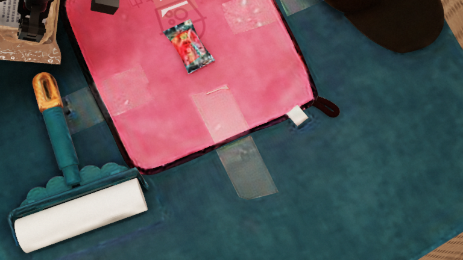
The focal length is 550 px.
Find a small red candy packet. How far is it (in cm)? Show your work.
Pixel: (181, 41)
Endpoints: (176, 25), (201, 67)
Size in the image = sqrt((201 - 176)^2 + (67 - 25)^2) = 49 px
True size: about 7.1 cm
Distance from the camera = focal length * true size / size in the image = 550 * 7.1 / 49 = 79.7 cm
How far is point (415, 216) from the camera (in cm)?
75.8
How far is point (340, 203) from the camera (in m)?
0.753
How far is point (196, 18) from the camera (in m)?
0.776
